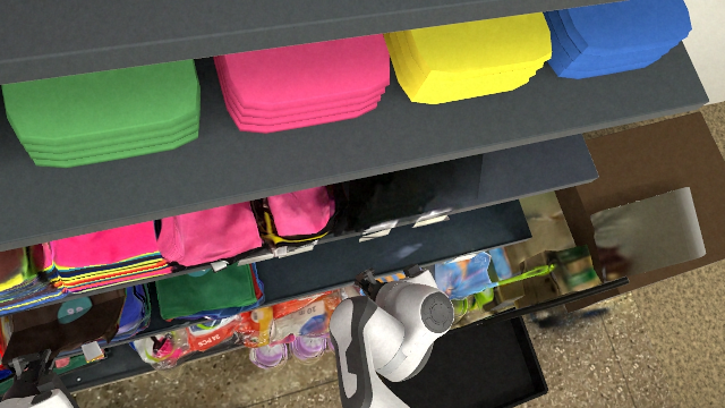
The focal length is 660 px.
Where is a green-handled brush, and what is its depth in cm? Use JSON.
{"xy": [523, 275], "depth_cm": 199.8}
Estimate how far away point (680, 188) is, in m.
2.249
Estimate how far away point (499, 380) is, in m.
2.210
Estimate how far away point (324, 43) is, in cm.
91.3
